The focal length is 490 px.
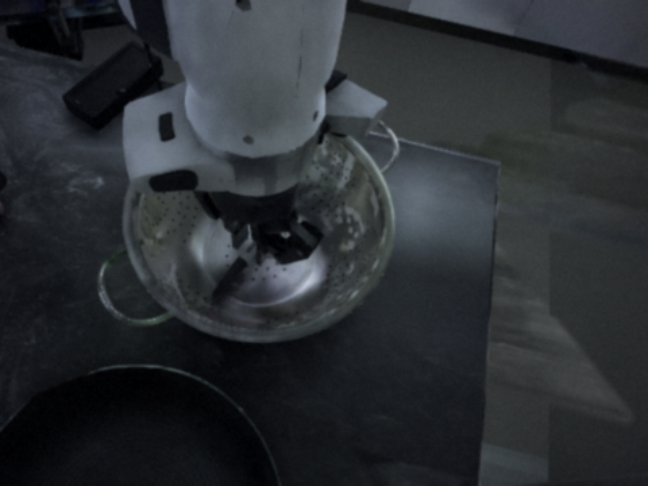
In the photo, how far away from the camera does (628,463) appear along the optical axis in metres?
1.56

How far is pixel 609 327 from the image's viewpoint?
175.3 cm

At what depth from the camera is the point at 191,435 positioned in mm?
449

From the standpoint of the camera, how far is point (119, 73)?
1.937 feet

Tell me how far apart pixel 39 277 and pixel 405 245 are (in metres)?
0.40

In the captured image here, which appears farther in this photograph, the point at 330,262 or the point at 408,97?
the point at 408,97

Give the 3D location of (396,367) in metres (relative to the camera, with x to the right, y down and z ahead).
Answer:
(0.074, 0.129, 0.510)

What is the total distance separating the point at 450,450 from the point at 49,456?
376 mm

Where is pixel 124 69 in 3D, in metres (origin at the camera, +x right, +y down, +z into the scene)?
(-0.250, -0.218, 0.594)

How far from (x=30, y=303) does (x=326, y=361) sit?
31.1 cm

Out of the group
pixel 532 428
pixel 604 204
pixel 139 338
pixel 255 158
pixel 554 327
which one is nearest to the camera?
pixel 255 158

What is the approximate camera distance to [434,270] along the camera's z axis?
0.56m

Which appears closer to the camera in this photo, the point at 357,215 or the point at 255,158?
the point at 255,158

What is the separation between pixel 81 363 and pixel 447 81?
2037 millimetres

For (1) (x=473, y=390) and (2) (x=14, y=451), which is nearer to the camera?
(2) (x=14, y=451)

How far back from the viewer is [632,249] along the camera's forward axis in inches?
75.10

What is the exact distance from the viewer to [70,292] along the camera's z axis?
0.49 metres

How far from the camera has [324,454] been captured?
0.46m

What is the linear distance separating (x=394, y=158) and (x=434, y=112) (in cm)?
170.6

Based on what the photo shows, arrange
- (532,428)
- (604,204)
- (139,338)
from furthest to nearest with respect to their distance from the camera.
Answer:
(604,204) → (532,428) → (139,338)

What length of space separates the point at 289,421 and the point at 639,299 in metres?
1.77

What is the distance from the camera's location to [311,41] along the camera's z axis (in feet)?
0.73

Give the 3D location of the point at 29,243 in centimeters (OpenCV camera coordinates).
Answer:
(-32.1, 0.1, 50.9)
